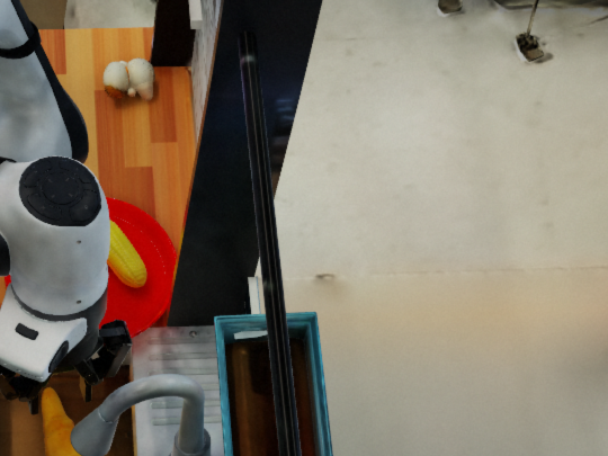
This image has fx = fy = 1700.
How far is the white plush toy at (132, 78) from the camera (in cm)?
192.5
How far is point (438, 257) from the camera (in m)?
2.530
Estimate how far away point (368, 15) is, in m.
2.761
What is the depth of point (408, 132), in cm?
264.5
